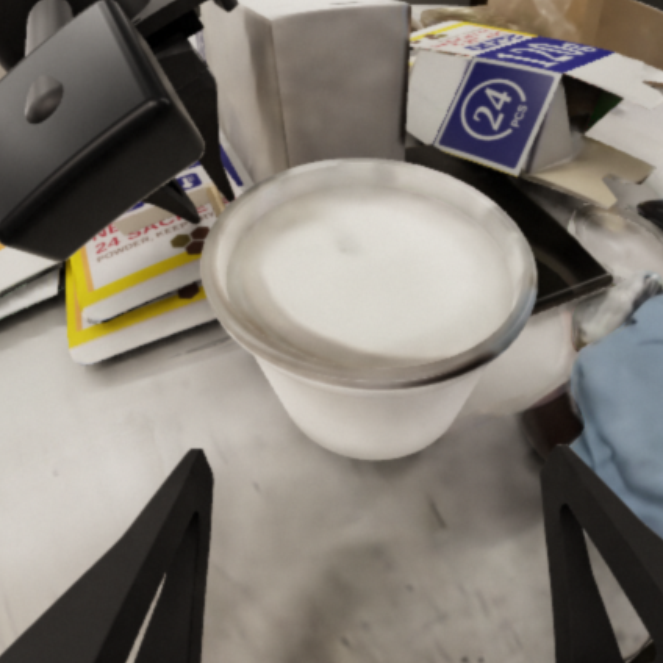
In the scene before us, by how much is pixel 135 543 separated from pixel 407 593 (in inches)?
3.67

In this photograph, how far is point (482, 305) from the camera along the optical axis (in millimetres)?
118

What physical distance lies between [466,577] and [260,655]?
0.072 m

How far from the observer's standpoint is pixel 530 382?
17.8 cm

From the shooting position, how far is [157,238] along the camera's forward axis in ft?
0.688

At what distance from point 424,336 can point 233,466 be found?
0.088m

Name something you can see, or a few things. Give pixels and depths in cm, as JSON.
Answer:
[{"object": "white tub", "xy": [341, 332], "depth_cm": 11.2}]

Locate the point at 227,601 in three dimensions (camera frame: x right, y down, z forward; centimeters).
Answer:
(-3.4, 8.6, 12.5)

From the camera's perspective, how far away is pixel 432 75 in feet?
0.937

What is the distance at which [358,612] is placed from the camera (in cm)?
12.3

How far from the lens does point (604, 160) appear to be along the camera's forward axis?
0.250 metres

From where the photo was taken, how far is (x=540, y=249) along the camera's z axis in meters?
0.220

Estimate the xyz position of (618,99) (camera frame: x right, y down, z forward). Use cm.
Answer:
(19.8, -16.6, 24.3)

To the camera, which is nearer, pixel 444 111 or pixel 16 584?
pixel 16 584

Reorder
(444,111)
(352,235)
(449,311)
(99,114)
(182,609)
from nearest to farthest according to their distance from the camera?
(99,114)
(182,609)
(449,311)
(352,235)
(444,111)

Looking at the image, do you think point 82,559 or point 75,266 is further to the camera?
point 75,266

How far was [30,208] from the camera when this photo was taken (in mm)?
66

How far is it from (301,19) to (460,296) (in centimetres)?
11.2
